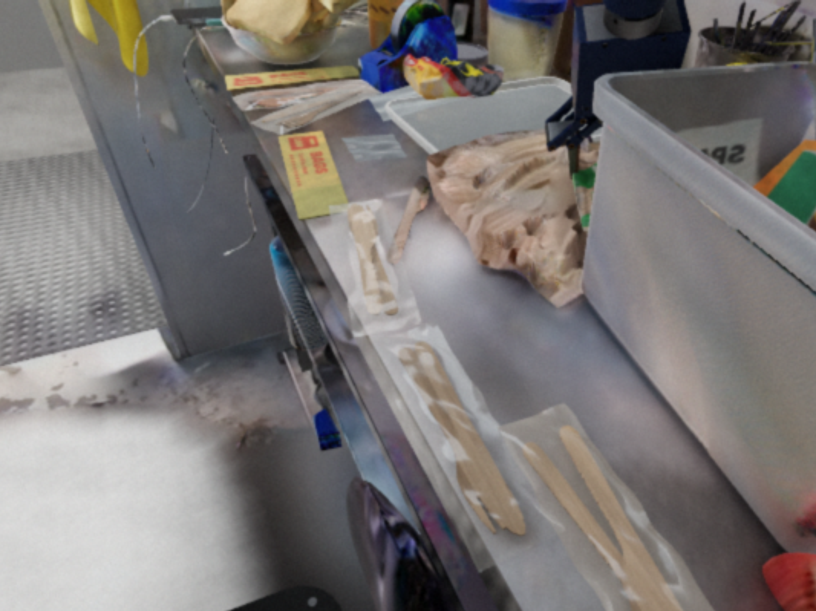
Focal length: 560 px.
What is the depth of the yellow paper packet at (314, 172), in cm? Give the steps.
Physical size ≈ 5.2 cm
Edges: (289, 179), (335, 168)
Apparent size = √((335 − 289)² + (179 − 168)²) = 47 px
Depth = focal length × physical size ÷ apparent size = 560 × 5.2 ÷ 47 = 62.0 cm
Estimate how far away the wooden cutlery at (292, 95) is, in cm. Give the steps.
Physical size ≈ 18.2 cm
Edges: (236, 103), (370, 85)
Apparent size = √((370 − 236)² + (103 − 85)²) = 135 px
Depth = focal length × physical size ÷ apparent size = 560 × 18.2 ÷ 135 = 75.5 cm
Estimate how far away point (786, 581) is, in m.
0.29
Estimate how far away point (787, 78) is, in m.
0.45
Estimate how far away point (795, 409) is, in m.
0.29
